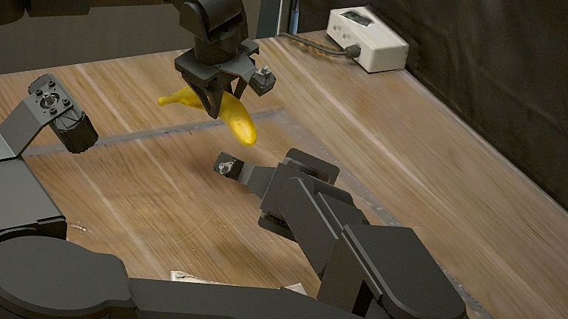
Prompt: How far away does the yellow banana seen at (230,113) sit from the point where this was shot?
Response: 2.13 m

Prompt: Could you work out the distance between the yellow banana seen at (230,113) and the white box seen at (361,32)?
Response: 0.48 m

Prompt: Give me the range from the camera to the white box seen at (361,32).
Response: 2.54 m

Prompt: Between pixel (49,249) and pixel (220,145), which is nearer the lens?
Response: pixel (49,249)

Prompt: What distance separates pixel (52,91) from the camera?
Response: 1.52 m

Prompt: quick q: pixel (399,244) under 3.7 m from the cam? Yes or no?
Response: yes

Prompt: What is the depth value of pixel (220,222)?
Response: 2.11 m

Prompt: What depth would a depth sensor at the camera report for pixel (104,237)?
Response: 2.04 m

